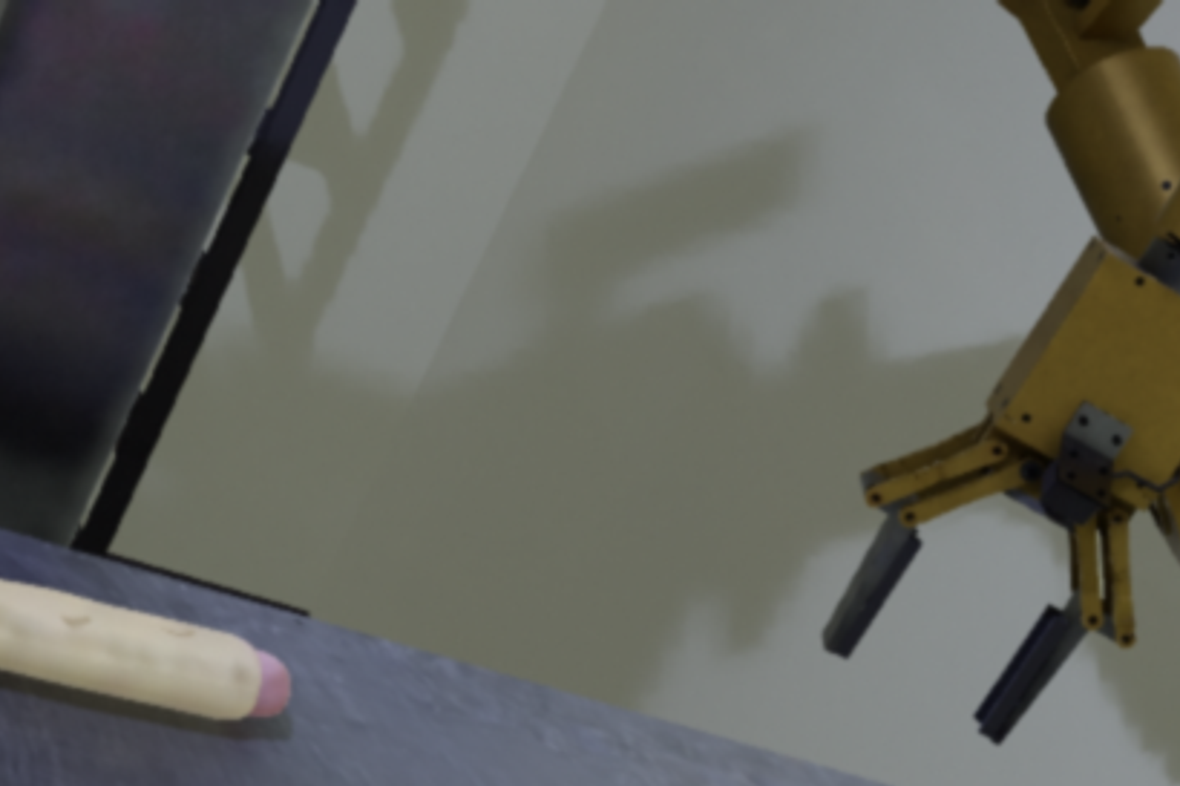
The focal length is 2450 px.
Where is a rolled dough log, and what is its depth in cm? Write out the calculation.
Pixel: (254, 689)
Edges: (92, 690), (112, 604)
Span in pixels = sqrt((112 - 92)**2 + (690 - 604)**2) = 88 px
Actual span ~ 4.1 cm
Depth = focal length * actual span / span in pixels = 2450 * 4.1 / 88 = 114.1 cm
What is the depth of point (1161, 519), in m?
1.26
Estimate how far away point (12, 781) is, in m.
1.01
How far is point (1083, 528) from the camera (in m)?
1.13
